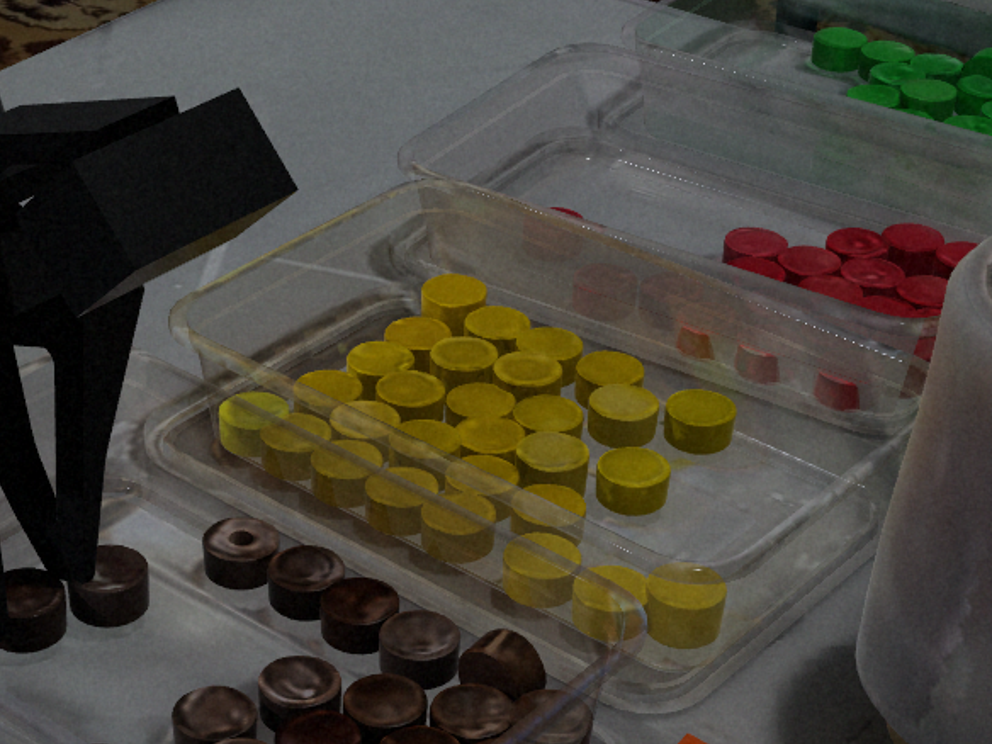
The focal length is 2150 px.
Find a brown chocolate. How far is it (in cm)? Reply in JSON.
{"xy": [284, 676], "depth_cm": 48.4}
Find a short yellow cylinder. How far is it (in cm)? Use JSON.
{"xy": [614, 417], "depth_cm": 56.8}
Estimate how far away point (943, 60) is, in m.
0.753
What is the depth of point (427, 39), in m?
0.800
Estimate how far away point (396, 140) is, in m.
0.732
